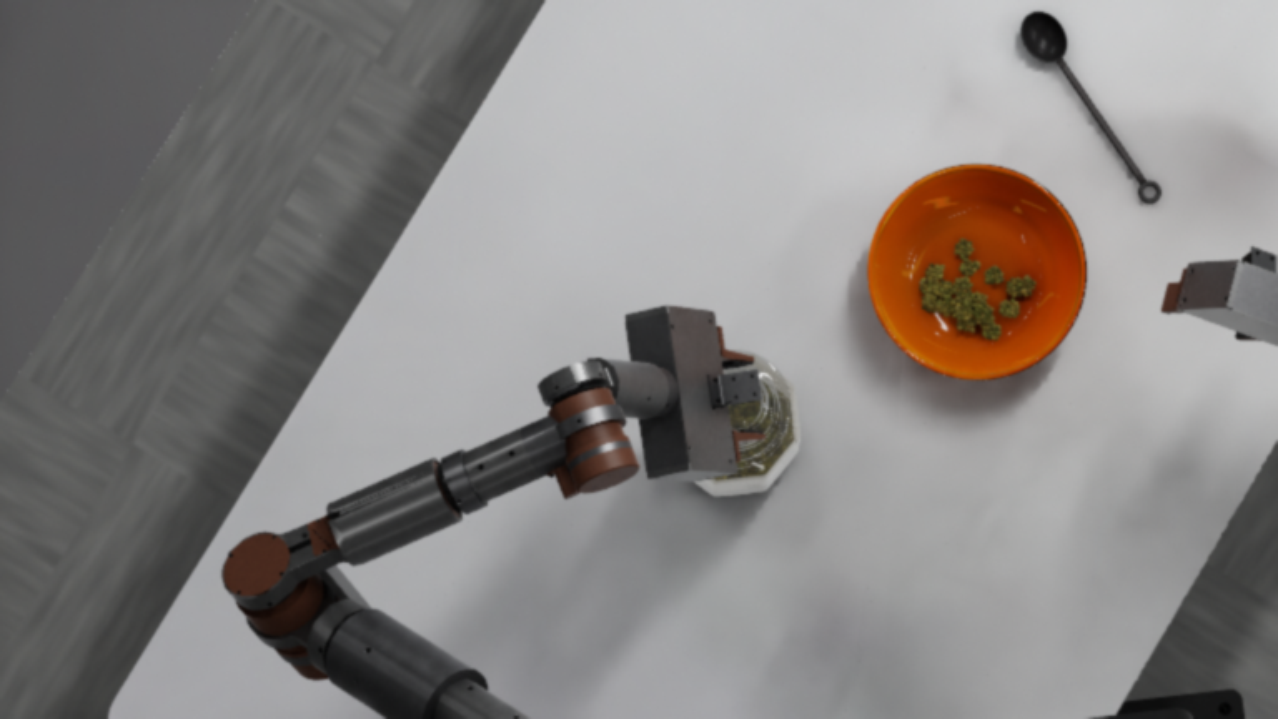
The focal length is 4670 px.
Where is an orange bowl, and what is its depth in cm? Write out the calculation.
Location: (1052, 255)
Endpoints: (900, 194), (1054, 349)
Apparent span = sqrt((1054 - 900)^2 + (349 - 194)^2) = 218 px
Real span: about 20.2 cm
Depth = focal length * real span / apparent span = 4670 * 20.2 / 218 = 432.7 cm
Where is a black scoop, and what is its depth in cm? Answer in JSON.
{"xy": [1045, 40], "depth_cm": 438.8}
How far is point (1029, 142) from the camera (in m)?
4.376
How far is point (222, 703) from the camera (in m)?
4.308
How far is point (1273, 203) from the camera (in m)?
4.365
